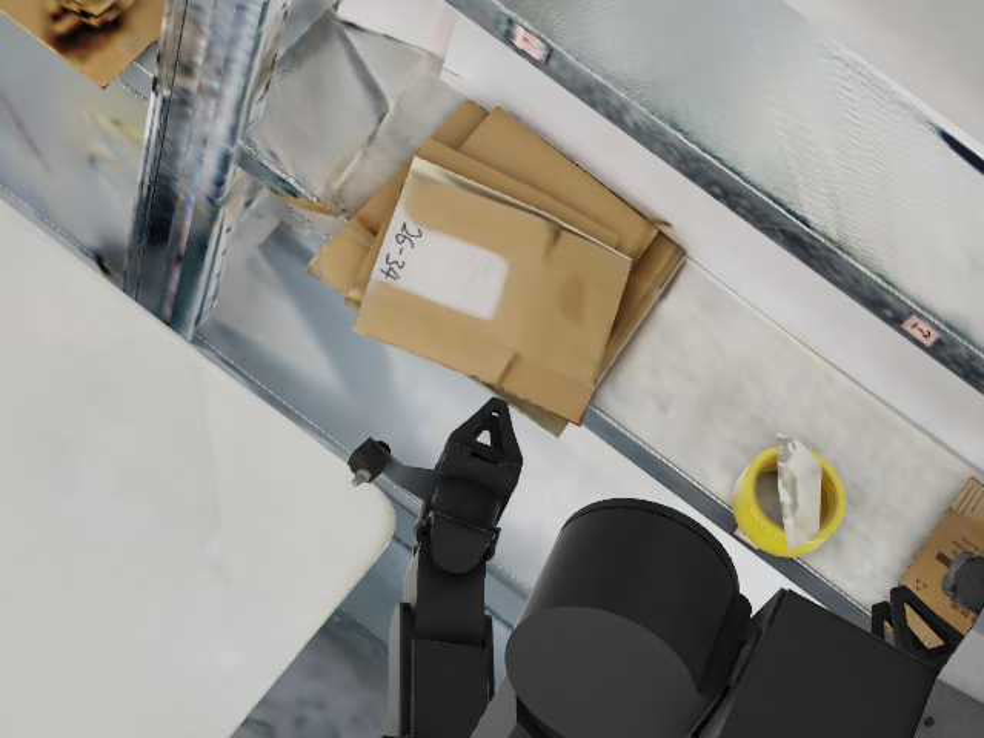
true width of the flat carton seen at x=506, y=300 = 0.22 m
